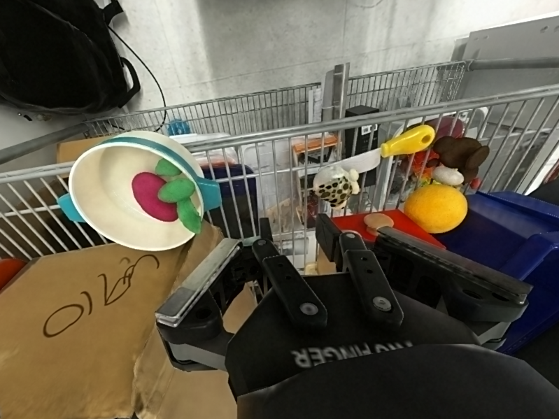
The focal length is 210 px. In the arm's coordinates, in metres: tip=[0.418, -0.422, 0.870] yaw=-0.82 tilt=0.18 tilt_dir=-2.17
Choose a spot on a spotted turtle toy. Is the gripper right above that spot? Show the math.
Spotted turtle toy: pixel (334, 180)
Going straight down, the gripper lands at: (245, 104)
Error right in the image ≈ 0.073 m
Error up in the image ≈ -0.009 m
Image right, in the arm's axes = (cos(yaw), sin(yaw)) = (cos(-0.82), sin(-0.82)) = (0.682, -0.731)
Image up, in the arm's axes = (-sin(yaw), cos(yaw)) = (0.731, 0.682)
Move = error right × image right + error up × image up = 0.073 × (0.682, -0.731) + (-0.009) × (0.731, 0.682) = (0.043, -0.060) m
Goal = tip + move = (0.418, -0.422) + (0.043, -0.060) = (0.461, -0.482) m
Length of the move = √(0.043² + (-0.060)²) = 0.074 m
Lined up (within 0.02 m)? 0.074 ≥ 0.02, so no
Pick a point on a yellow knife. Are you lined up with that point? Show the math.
Yellow knife: pixel (419, 140)
Going straight down, the gripper lands at: (245, 104)
Error right in the image ≈ 0.170 m
Error up in the image ≈ 0.027 m, ignoring height (the point only appears below the landing spot because of the viewpoint)
Image right, in the arm's axes = (cos(yaw), sin(yaw)) = (cos(-0.82), sin(-0.82)) = (0.682, -0.731)
Image up, in the arm's axes = (-sin(yaw), cos(yaw)) = (0.731, 0.682)
Move = error right × image right + error up × image up = 0.170 × (0.682, -0.731) + 0.027 × (0.731, 0.682) = (0.136, -0.106) m
Goal = tip + move = (0.418, -0.422) + (0.136, -0.106) = (0.554, -0.528) m
Length of the move = √(0.136² + (-0.106)²) = 0.172 m
Lined up (within 0.02 m)? 0.172 ≥ 0.02, so no
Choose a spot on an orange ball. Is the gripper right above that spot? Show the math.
Orange ball: pixel (427, 207)
Going straight down, the gripper lands at: (245, 104)
Error right in the image ≈ 0.193 m
Error up in the image ≈ -0.049 m
Image right, in the arm's axes = (cos(yaw), sin(yaw)) = (cos(-0.82), sin(-0.82)) = (0.682, -0.731)
Image up, in the arm's axes = (-sin(yaw), cos(yaw)) = (0.731, 0.682)
Move = error right × image right + error up × image up = 0.193 × (0.682, -0.731) + (-0.049) × (0.731, 0.682) = (0.096, -0.175) m
Goal = tip + move = (0.418, -0.422) + (0.096, -0.175) = (0.514, -0.597) m
Length of the move = √(0.096² + (-0.175)²) = 0.200 m
Lined up (within 0.02 m)? 0.200 ≥ 0.02, so no
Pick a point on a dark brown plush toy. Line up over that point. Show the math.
Dark brown plush toy: pixel (464, 151)
Going straight down, the gripper lands at: (245, 104)
Error right in the image ≈ 0.227 m
Error up in the image ≈ 0.012 m, ignoring height (the point only appears below the landing spot because of the viewpoint)
Image right, in the arm's axes = (cos(yaw), sin(yaw)) = (cos(-0.82), sin(-0.82)) = (0.682, -0.731)
Image up, in the arm's axes = (-sin(yaw), cos(yaw)) = (0.731, 0.682)
Move = error right × image right + error up × image up = 0.227 × (0.682, -0.731) + 0.012 × (0.731, 0.682) = (0.164, -0.158) m
Goal = tip + move = (0.418, -0.422) + (0.164, -0.158) = (0.582, -0.580) m
Length of the move = √(0.164² + (-0.158)²) = 0.228 m
Lined up already (within 0.02 m)? 0.228 ≥ 0.02, so no
